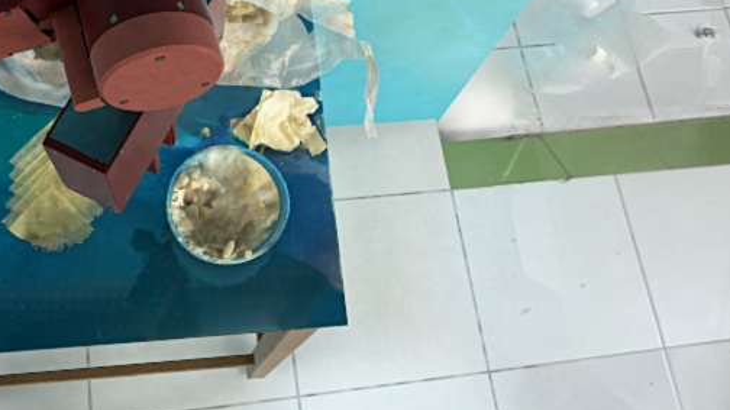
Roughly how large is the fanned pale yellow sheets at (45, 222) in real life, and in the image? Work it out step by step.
True size: about 5.8 cm
Opposite edges: (29, 206), (69, 246)
Apparent size = sqrt((69 - 29)^2 + (246 - 206)^2) = 57 px
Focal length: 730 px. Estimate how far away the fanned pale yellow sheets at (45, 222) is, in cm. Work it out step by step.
Depth = focal length * true size / apparent size = 730 * 5.8 / 57 = 74.3 cm
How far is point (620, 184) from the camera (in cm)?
167.6
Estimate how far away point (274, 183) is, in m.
0.72
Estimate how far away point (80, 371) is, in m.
1.21
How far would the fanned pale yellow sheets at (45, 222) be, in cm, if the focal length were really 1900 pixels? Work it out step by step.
Depth = focal length * true size / apparent size = 1900 * 5.8 / 57 = 193.3 cm
